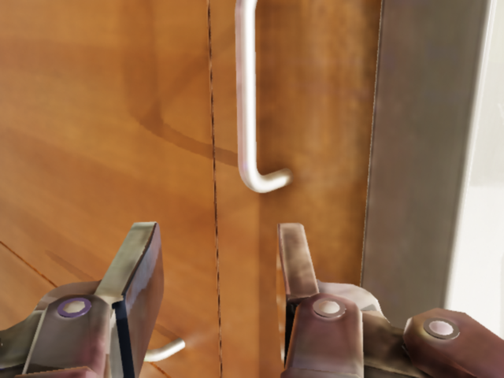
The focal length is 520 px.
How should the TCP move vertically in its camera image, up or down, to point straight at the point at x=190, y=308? I'd say down.
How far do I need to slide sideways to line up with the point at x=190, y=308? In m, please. Around 0.036 meters left.
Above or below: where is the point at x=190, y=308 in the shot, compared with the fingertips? The point at x=190, y=308 appears below the fingertips in the shot.
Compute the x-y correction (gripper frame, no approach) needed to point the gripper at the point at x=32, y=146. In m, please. Move 0.208 meters left and 0.077 meters down.
